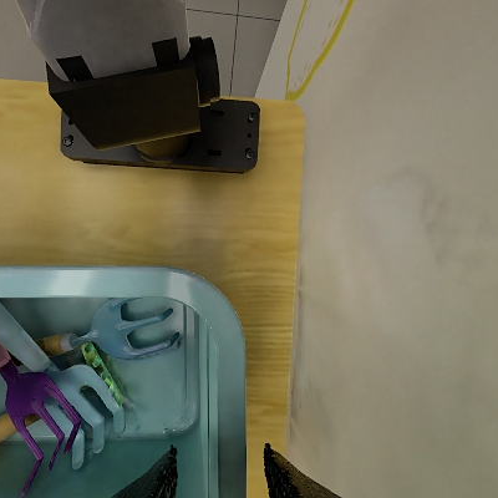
[request] In the gripper's own frame, where vertically is pixel column 174, row 191 compared with the gripper's line of pointing? I need it in mm. Use a full sentence.
[reply] To line the gripper up with pixel column 174, row 191 in its own frame, it must move 184mm up.
[request] Determine the left-right offset of the purple rake located at column 32, row 395 from the fingertips. I need it in mm. Use a full sentence.
[reply] The sideways correction needed to align the end effector with the purple rake located at column 32, row 395 is 180mm to the left.
[request] How far do I shift left or right to line up with pixel column 278, row 362? I need it in mm. Use a full sentence.
[reply] Centering the tool tip on pixel column 278, row 362 calls for a sideways translation of 72mm to the right.
[request] How far should I advance the hand so its fingertips are level with the purple rake located at column 32, row 395? I need it in mm. Use a full sentence.
[reply] The purple rake located at column 32, row 395 lies ahead of the gripper tips, along the gripper axis, by 114mm.
